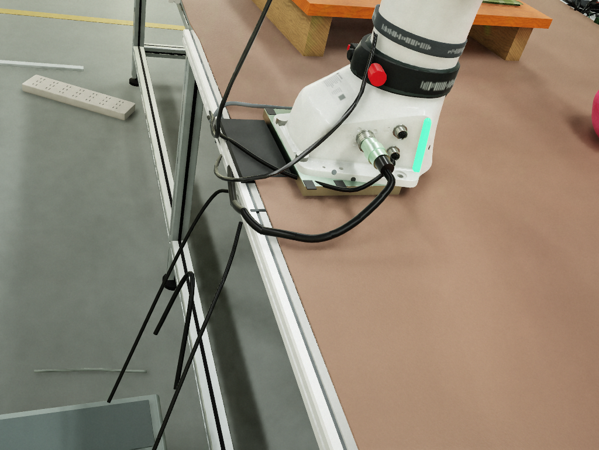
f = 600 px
[request] Which object lies further away from the lens, the spot at (x=307, y=268) or the spot at (x=166, y=102)?
[reply] the spot at (x=166, y=102)
[request] Which is further off, the power strip located at (x=42, y=82) or the spot at (x=574, y=408)?
[reply] the power strip located at (x=42, y=82)
[request] Depth reading at the spot at (x=217, y=430) (centimeters)? A rough figure will do.
[reply] 110 centimeters
